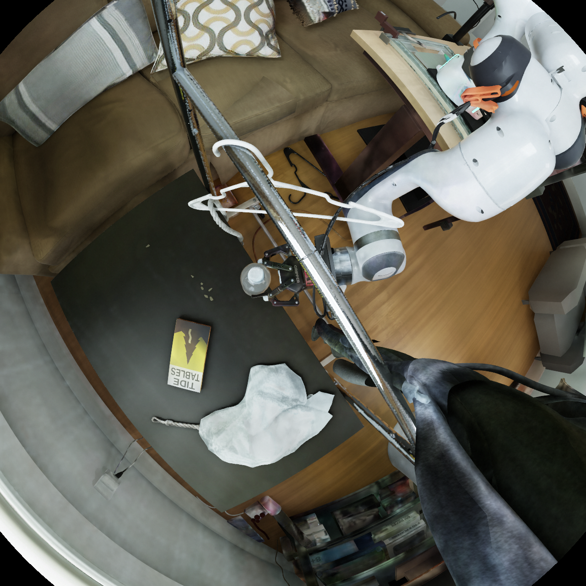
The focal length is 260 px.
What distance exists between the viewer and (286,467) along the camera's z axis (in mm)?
659

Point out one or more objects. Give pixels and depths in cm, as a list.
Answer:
- grey striped pillow [103,70]: 48.7 cm
- clear plastic bottle [257,288]: 48.6 cm
- white hanger [398,222]: 38.6 cm
- yellow book [192,374]: 60.3 cm
- clothes rack [320,280]: 25.5 cm
- white cloth [281,428]: 61.4 cm

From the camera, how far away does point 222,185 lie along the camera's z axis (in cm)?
106.6

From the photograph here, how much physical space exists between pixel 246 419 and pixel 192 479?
0.998 feet

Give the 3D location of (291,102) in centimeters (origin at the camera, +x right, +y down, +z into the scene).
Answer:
(-0.4, -64.1, 71.5)

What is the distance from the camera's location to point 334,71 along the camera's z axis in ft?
2.385

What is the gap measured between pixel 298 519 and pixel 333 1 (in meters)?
2.568

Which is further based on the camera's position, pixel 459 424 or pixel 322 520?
pixel 322 520

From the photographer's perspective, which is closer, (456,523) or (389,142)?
(456,523)

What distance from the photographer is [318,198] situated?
1163mm

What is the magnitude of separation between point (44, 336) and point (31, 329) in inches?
3.12

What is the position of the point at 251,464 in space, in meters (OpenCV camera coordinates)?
(-0.106, 0.435, 0.555)

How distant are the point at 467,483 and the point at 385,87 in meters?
1.322

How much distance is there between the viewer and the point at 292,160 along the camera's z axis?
1.145 metres

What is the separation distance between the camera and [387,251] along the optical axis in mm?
440

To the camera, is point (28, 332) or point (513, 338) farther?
point (513, 338)

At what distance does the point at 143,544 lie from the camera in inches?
19.99

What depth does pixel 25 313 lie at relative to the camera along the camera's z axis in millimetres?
736
